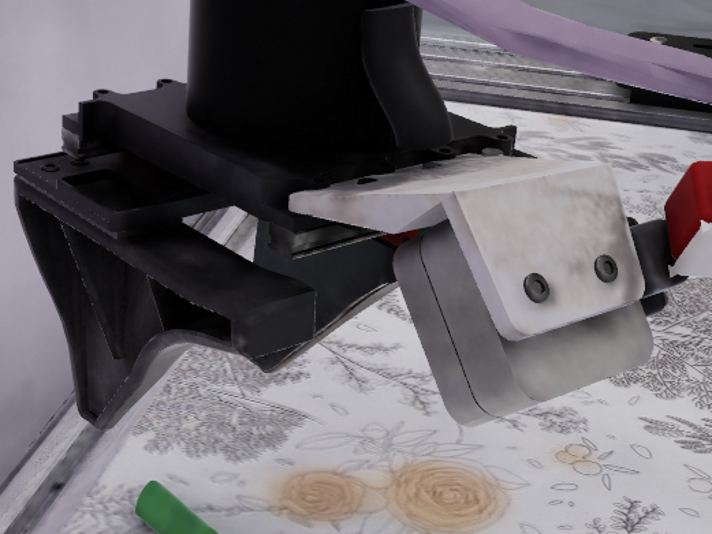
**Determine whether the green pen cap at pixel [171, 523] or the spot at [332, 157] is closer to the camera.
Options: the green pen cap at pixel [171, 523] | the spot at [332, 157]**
the spot at [332, 157]

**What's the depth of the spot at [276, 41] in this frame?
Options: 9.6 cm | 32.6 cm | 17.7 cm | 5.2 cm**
32.6 cm

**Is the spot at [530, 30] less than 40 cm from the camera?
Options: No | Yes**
Yes

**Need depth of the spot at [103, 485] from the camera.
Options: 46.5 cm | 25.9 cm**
46.5 cm

